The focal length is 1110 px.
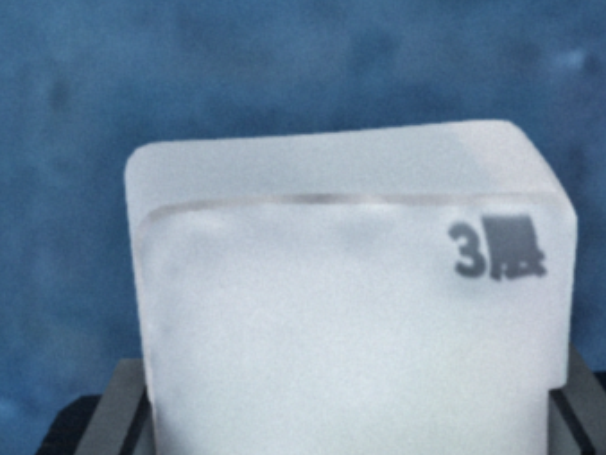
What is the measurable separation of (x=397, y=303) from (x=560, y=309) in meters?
0.020

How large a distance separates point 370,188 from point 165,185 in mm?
25

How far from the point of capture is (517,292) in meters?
0.130

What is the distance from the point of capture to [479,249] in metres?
0.129

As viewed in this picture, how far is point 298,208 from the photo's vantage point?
0.129 meters

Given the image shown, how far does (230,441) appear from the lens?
0.444ft

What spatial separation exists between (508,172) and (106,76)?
74mm

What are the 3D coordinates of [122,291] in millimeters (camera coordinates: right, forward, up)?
(-30, 188, -11)

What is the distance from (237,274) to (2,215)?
6.9cm

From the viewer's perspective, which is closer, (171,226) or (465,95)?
(171,226)

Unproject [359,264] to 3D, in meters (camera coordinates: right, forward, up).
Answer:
(0.007, 0.129, -0.004)

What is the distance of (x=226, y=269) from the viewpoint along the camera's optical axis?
13.0 cm

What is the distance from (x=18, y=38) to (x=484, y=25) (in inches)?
2.91

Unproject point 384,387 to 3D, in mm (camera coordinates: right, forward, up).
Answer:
(10, 133, -19)

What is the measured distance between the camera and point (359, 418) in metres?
0.134

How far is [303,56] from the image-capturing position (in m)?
0.178

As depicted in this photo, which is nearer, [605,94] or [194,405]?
[194,405]

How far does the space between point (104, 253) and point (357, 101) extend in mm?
49

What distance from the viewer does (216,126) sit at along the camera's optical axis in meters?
0.180

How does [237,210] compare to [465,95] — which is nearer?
[237,210]

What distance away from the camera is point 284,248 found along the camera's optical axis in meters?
0.129
